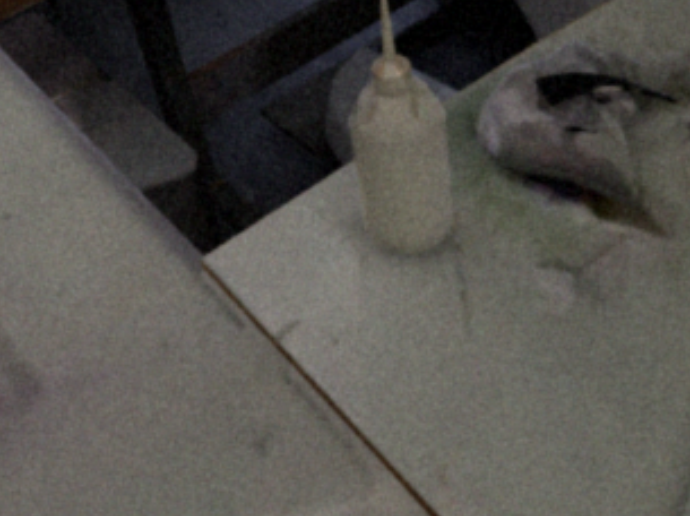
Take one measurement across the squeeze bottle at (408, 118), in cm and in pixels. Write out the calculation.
Real size ≈ 6.1 cm
Edge pixels: (348, 124), (445, 116)
Size in pixels = √((445 − 348)² + (124 − 116)²) = 97 px
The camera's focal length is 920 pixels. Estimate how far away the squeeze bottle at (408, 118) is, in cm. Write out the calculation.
Distance = focal length × real size ÷ size in pixels = 920 × 6.1 ÷ 97 = 57.9 cm
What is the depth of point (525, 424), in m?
0.529
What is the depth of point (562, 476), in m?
0.502
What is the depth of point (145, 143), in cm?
122.6
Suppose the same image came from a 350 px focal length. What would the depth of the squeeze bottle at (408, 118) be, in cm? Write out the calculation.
Distance = focal length × real size ÷ size in pixels = 350 × 6.1 ÷ 97 = 22.0 cm
